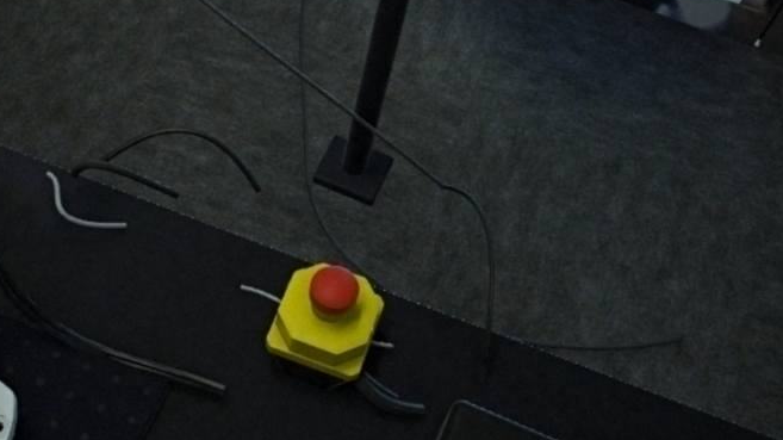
Question: What's the actual width across the stop button, in inches?
Answer: 2.9

Question: Distance of the stop button from the lens, in inches?
Answer: 31.4

